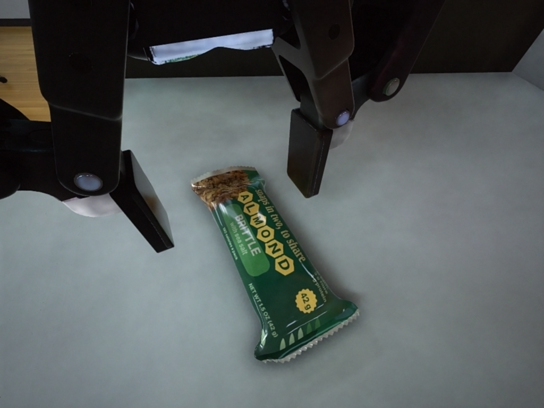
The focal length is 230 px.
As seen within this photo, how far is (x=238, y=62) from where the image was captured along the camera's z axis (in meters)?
0.317

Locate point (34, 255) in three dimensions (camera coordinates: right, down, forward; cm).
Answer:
(-15.9, 3.5, 15.3)

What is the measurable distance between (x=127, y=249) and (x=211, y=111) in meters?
0.183

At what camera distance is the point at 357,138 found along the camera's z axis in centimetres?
23.5

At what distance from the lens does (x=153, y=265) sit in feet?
0.486

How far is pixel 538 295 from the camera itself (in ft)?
0.444

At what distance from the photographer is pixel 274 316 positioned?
10.9cm

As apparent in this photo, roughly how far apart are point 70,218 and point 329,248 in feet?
0.631

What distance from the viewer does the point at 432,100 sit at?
0.934ft

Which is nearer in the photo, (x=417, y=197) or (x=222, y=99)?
(x=417, y=197)

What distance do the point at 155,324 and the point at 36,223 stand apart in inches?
5.07

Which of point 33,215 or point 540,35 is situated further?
point 540,35

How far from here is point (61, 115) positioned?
4.6 cm

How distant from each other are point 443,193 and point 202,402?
0.707 feet

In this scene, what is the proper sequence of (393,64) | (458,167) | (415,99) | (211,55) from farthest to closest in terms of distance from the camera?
1. (211,55)
2. (415,99)
3. (458,167)
4. (393,64)

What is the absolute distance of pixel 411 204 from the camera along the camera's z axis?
18.0 centimetres

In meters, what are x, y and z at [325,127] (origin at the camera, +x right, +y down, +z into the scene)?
(0.020, -0.029, 0.086)

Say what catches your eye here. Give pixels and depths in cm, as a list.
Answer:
- green candy bar (283, 270): 11.9 cm
